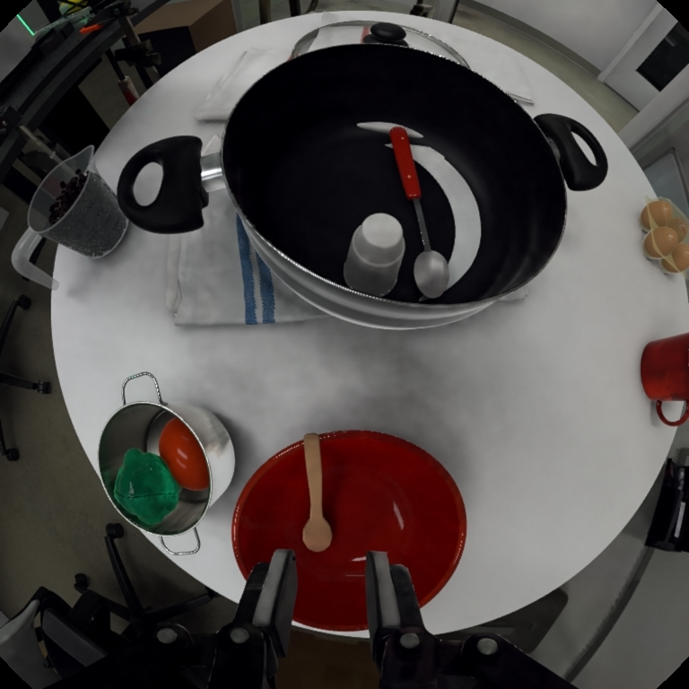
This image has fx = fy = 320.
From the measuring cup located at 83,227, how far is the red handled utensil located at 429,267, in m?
It's about 0.307 m.
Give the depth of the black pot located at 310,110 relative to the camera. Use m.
Around 0.246 m.
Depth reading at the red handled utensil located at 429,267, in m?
Estimated at 0.260 m.
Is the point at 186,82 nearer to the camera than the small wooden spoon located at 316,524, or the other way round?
The small wooden spoon located at 316,524, it seems.
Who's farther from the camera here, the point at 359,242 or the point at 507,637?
The point at 507,637, by depth.
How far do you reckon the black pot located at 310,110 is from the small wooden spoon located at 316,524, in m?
Just about 0.357 m.
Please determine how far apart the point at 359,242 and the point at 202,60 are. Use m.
Roughly 0.429 m.
